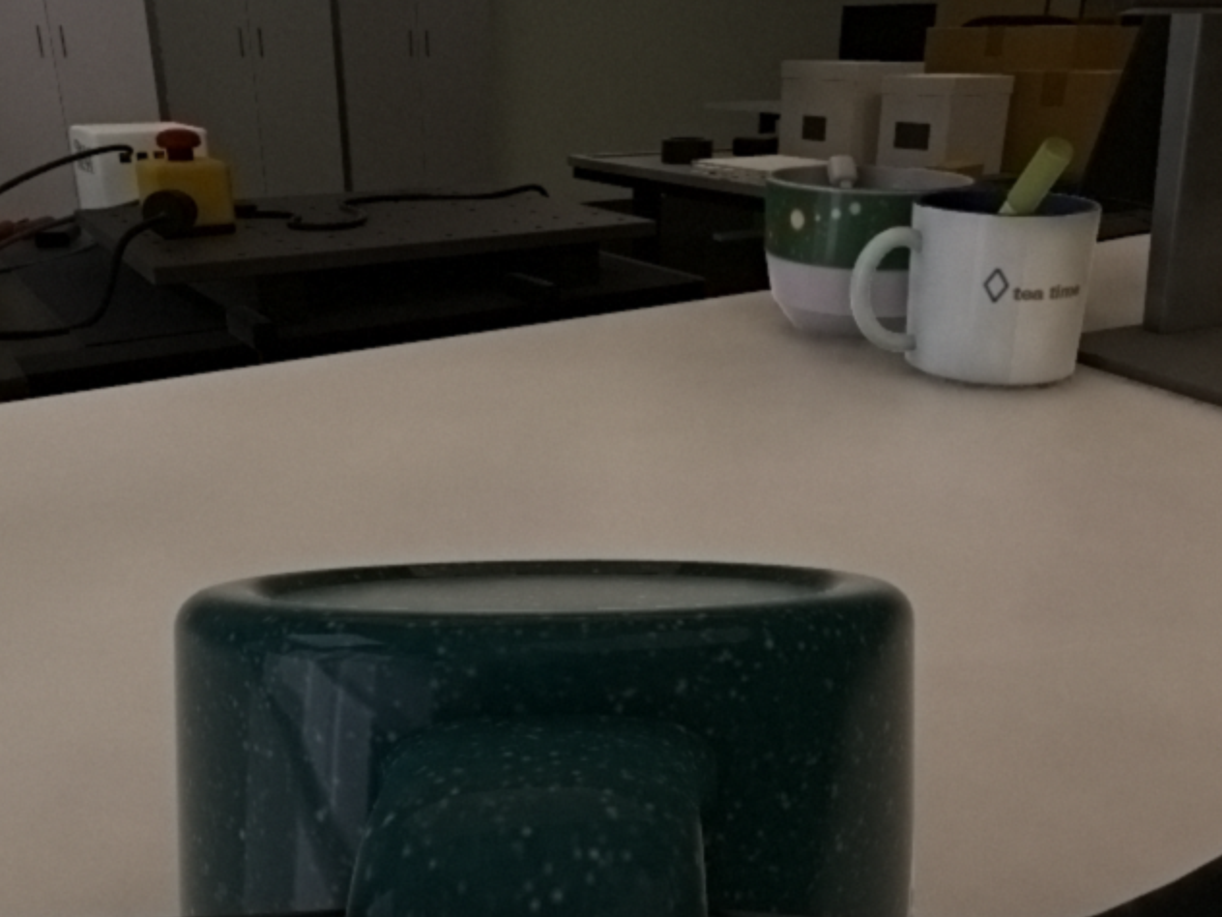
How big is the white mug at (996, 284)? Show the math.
Real size ≈ 12.5 cm
Endpoints: (856, 261), (1086, 300)
Size in the image = sqrt((1086 - 856)^2 + (300 - 261)^2) = 233 px
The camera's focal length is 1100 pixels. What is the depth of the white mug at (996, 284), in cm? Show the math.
Distance = focal length * real size / size in the image = 1100 * 12.5 / 233 = 59.0 cm
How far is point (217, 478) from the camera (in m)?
0.48
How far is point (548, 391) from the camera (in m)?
0.60
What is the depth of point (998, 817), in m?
0.27
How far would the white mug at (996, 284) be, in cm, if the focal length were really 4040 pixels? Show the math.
Distance = focal length * real size / size in the image = 4040 * 12.5 / 233 = 216.7 cm
